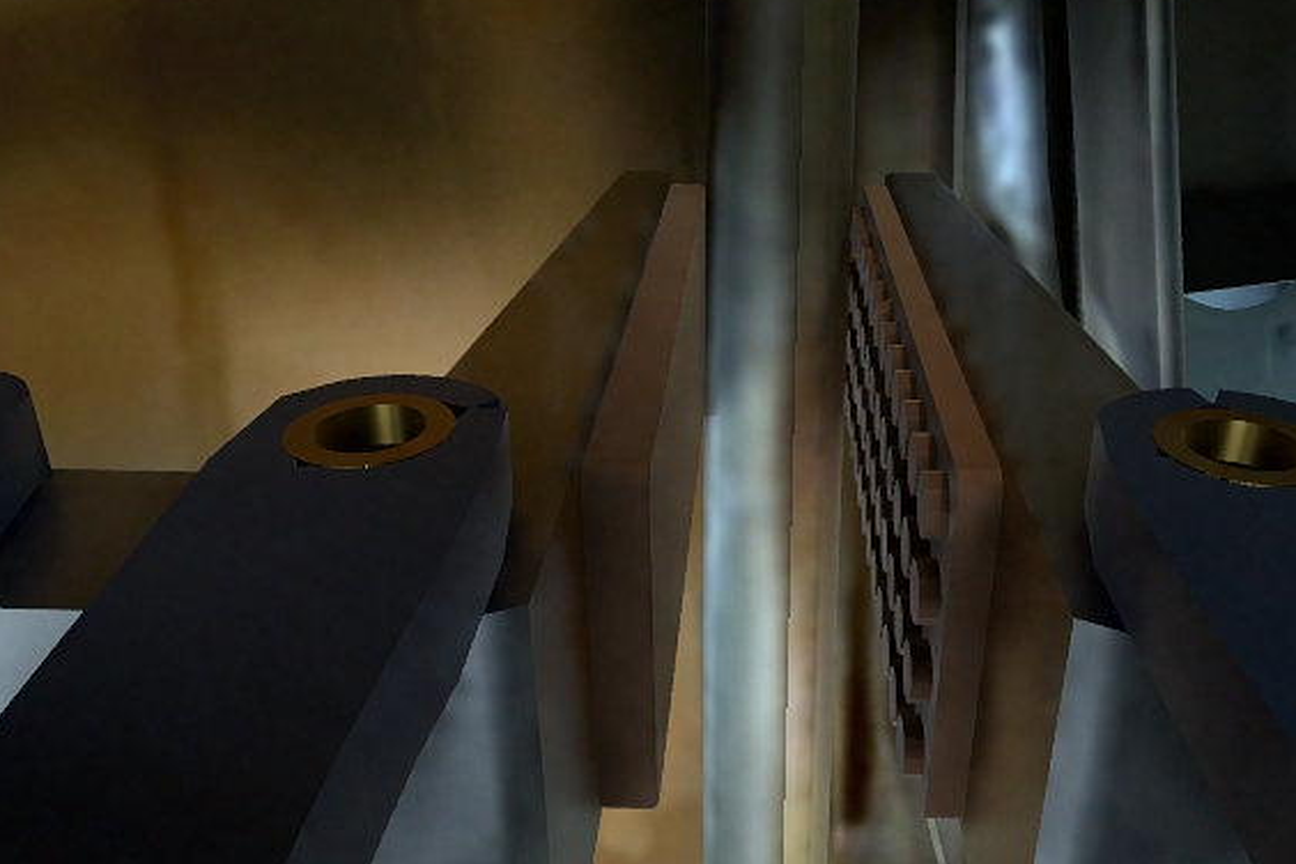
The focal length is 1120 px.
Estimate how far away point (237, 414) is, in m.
0.147
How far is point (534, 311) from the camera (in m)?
0.065
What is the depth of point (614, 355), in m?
0.060
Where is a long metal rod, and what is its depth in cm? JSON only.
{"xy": [782, 738], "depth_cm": 10.4}
